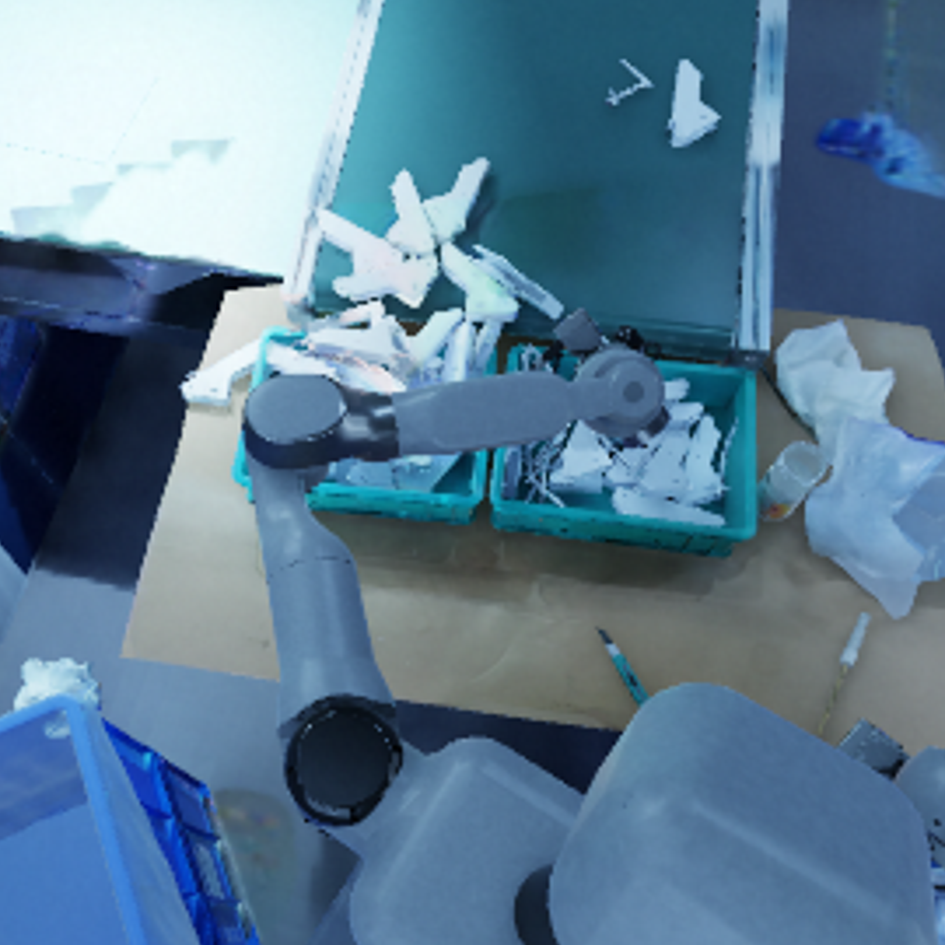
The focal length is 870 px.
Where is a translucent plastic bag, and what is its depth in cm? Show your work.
Position in the image: (939, 530)
Endpoints: (903, 615), (938, 441)
Size in the image = sqrt((938 - 903)**2 + (615 - 441)**2) = 177 px
Actual size ~ 22.9 cm
Distance from the camera = focal length * actual size / size in the image = 870 * 22.9 / 177 = 112.6 cm
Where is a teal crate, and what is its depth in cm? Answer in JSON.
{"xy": [449, 505], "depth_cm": 117.4}
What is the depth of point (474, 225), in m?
1.29
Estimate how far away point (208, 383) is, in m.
1.32
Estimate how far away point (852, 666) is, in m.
1.11
